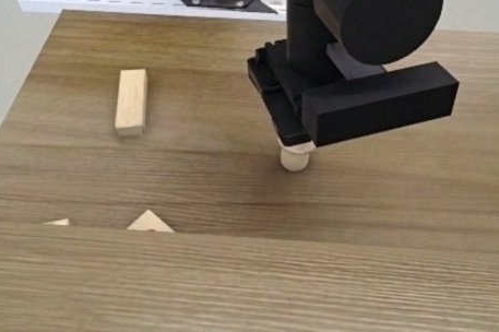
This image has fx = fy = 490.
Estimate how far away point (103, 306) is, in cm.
29.4
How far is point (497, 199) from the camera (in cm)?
49.4
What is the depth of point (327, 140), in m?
0.287
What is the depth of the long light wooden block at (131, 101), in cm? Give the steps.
Actual span ≈ 3.4 cm
Opposite edges: (117, 101), (146, 102)
Apparent span = √((146 − 117)² + (102 − 101)²) = 29 px
Distance from the camera = focal length × actual span / apparent span = 490 × 3.4 / 29 = 57.4 cm
